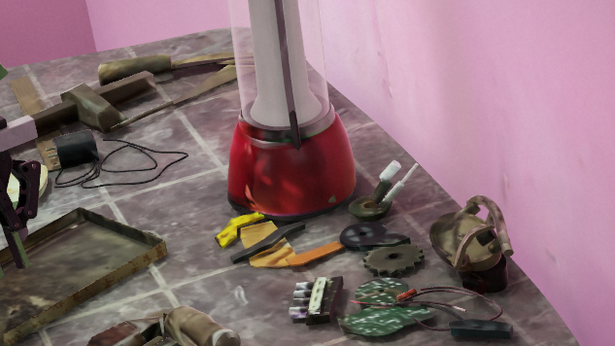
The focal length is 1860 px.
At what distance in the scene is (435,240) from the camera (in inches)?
76.31

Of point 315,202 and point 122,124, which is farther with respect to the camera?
point 122,124

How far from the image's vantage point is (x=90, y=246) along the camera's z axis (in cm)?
210.5

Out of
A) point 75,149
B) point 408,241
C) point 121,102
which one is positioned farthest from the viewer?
point 121,102

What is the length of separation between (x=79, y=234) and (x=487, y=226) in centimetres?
53.1

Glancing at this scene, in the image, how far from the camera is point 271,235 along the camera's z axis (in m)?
2.04

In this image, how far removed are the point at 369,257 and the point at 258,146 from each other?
0.628 feet

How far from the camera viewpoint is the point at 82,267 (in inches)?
81.25

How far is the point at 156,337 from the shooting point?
6.204 feet

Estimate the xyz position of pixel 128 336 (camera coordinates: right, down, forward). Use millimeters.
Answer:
(-181, 166, 1880)

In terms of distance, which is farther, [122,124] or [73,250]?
[122,124]

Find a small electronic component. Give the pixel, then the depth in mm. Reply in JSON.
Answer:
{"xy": [314, 300], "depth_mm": 1897}

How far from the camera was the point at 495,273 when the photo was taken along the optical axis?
1.88m

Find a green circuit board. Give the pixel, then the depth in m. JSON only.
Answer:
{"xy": [363, 324], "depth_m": 1.860}

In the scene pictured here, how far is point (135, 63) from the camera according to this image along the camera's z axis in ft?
8.14

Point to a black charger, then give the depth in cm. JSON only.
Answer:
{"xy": [71, 150], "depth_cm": 228.3}

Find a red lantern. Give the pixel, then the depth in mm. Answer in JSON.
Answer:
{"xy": [292, 135], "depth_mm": 2054}

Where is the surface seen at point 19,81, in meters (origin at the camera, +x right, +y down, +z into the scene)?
(-0.397, -0.127, 2.559)

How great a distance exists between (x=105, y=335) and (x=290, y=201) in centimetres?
29.4

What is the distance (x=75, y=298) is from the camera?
1.99 metres

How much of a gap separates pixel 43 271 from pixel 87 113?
13.85 inches
